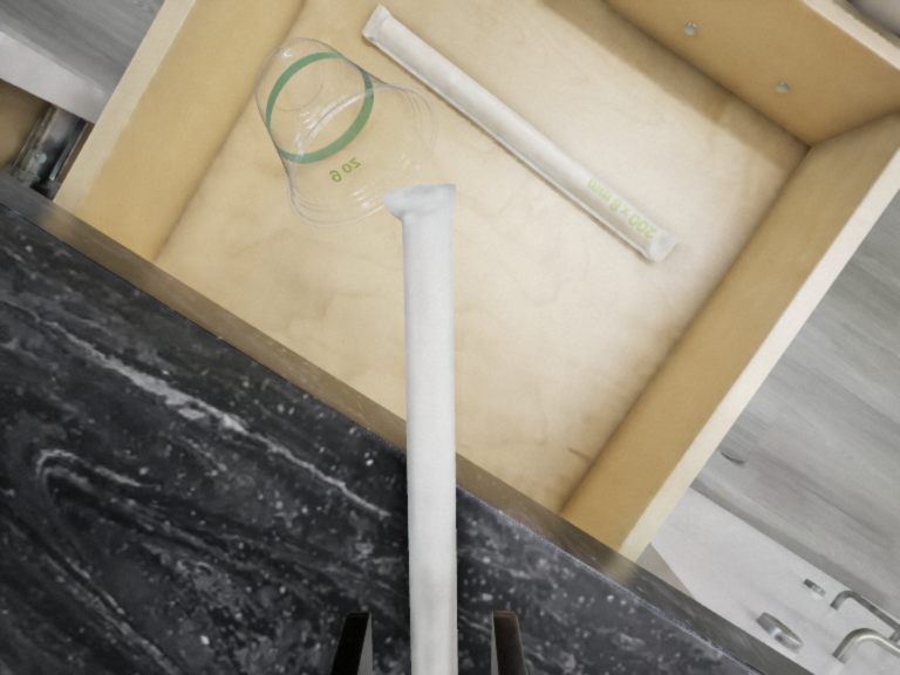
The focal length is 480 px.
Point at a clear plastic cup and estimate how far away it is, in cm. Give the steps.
Position in the image: (299, 102)
Edge pixels: (275, 146), (428, 96)
Span in the image = sqrt((428 - 275)**2 + (146 - 96)**2) = 161 px
True span ~ 8.5 cm
Distance = focal length * true span / span in the image = 480 * 8.5 / 161 = 25.3 cm
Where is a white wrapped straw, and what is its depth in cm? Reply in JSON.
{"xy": [420, 204], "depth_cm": 16.1}
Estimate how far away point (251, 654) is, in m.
0.18
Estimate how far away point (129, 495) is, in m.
0.18
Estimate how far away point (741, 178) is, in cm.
31.4
